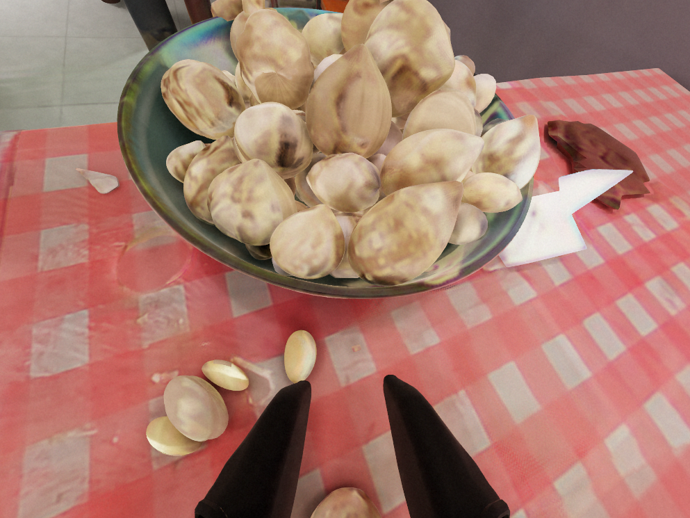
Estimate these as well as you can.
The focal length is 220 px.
Can you estimate how far point column 299, row 239 is from the mottled beige-brown teardrop at column 388, row 245?
a. 0.8 in
b. 1.5 in
b. 1.5 in
Quick one: depth of the mottled beige-brown teardrop at column 388, row 245?
a. 0.6 in
b. 2.0 in
c. 1.1 in
d. 3.5 in
d. 3.5 in
please estimate depth for point column 392, row 170
a. 1.1 in
b. 4.2 in
c. 2.2 in
b. 4.2 in
Distance, point column 331, row 192 to point column 392, row 170?
a. 0.4 in
b. 1.3 in
c. 0.7 in
b. 1.3 in
Give me the depth of point column 453, row 213.
a. 3.6 in
b. 2.3 in
a. 3.6 in
Which sits closer to the camera, point column 310, row 45 or point column 536, row 242, in this frame?
a. point column 310, row 45
b. point column 536, row 242
a. point column 310, row 45
Where along the depth axis is point column 299, row 239, counting from the camera?
a. 1.9 in
b. 3.7 in
b. 3.7 in
